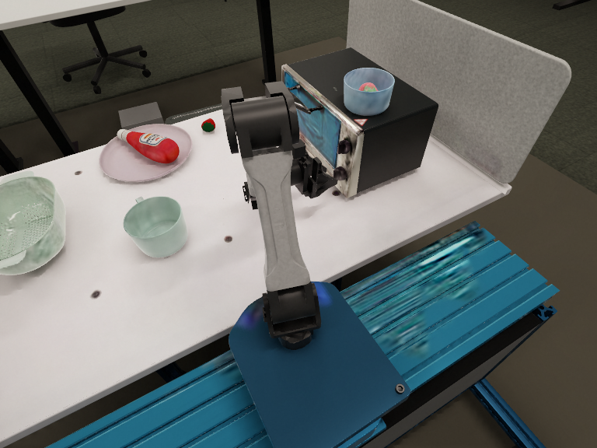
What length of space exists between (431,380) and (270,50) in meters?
2.16

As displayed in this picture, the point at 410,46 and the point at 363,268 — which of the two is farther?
the point at 363,268

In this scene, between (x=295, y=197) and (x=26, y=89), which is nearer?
(x=295, y=197)

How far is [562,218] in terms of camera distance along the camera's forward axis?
63.09 inches

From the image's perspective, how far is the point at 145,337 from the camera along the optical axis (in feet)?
2.27

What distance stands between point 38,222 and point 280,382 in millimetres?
766

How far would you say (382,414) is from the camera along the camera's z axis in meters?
0.51

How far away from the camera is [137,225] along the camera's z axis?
0.83m

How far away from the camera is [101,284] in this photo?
30.56 inches

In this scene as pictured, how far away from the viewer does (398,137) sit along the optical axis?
2.746 feet

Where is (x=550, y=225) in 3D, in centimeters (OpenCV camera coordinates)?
(112.6, 0.5, 158.1)

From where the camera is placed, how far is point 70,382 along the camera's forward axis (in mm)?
641

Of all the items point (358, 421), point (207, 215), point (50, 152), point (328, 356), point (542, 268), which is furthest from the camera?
point (50, 152)

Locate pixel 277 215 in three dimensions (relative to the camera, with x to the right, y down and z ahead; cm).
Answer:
(-2.8, -1.2, 47.5)

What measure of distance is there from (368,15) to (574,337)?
130.2cm

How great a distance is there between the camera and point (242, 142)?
436 millimetres

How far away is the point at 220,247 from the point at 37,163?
5.877ft
